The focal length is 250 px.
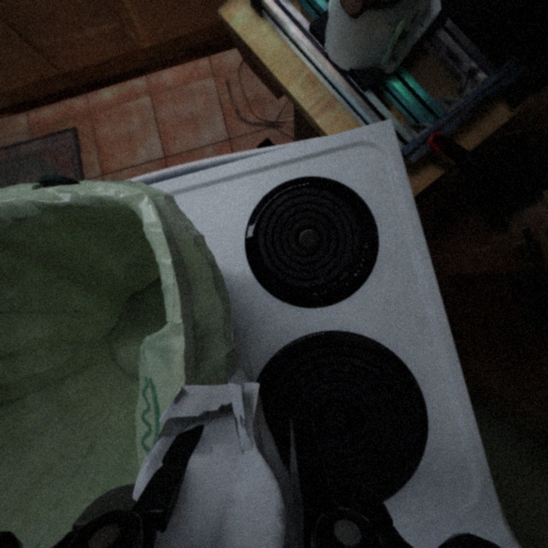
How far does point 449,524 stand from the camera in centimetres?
33.8

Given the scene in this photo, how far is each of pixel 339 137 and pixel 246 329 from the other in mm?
312

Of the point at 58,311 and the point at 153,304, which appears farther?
the point at 153,304

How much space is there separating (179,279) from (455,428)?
41.5 centimetres

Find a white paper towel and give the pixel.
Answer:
(257, 505)

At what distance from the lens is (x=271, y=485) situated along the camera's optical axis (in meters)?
0.06

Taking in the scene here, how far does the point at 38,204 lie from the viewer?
0.547ft

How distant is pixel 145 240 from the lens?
24.4 centimetres

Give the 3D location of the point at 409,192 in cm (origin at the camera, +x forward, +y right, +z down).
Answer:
(36.0, 19.3, -11.6)

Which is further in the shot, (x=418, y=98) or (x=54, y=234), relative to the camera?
(x=418, y=98)

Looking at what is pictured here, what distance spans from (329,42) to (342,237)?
1.363 ft

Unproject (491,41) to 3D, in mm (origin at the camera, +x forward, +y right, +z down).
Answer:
(521, 446, -478)

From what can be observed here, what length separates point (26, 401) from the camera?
224 millimetres

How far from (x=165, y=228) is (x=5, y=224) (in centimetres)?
10.3

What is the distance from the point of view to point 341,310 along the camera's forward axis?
365mm

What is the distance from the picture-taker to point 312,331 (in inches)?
14.41

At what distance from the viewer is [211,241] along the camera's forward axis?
0.38m

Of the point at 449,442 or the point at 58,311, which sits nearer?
the point at 58,311
